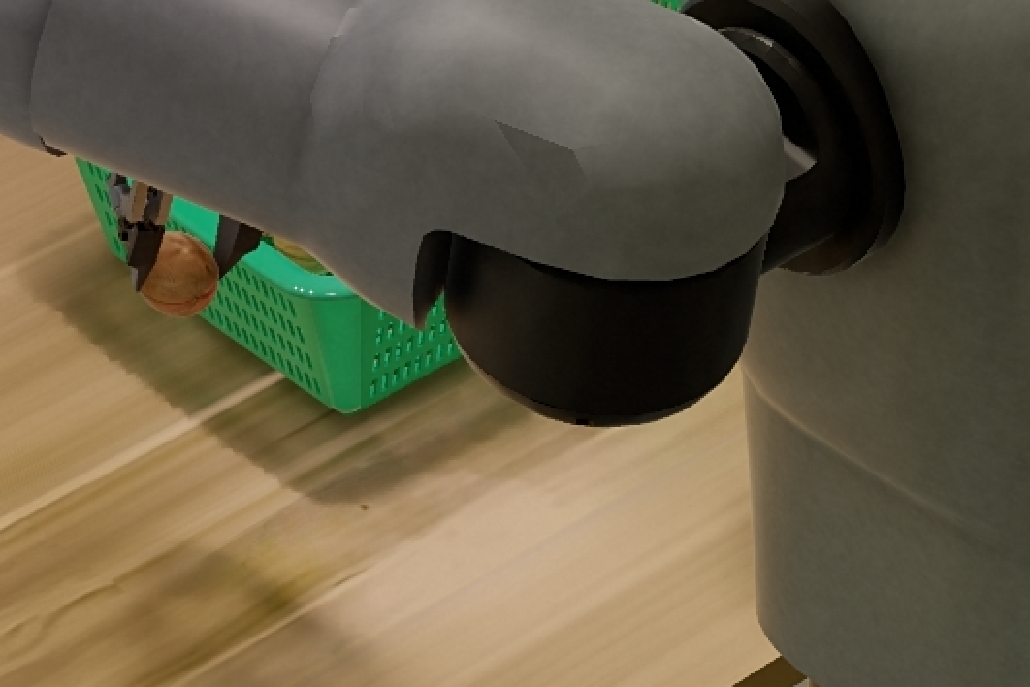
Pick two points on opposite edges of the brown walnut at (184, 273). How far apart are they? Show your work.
True size ~ 3.6 cm
Edges: (167, 315), (199, 240)
Size in pixels = sqrt((199 - 167)**2 + (315 - 240)**2) = 82 px
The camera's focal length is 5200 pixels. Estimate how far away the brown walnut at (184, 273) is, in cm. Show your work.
Depth = focal length * true size / size in pixels = 5200 * 3.6 / 82 = 228.3 cm
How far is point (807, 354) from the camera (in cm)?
179.4
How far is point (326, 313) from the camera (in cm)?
239.5
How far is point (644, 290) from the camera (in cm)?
163.7
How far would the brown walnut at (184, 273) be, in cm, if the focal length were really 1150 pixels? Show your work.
Depth = focal length * true size / size in pixels = 1150 * 3.6 / 82 = 50.5 cm
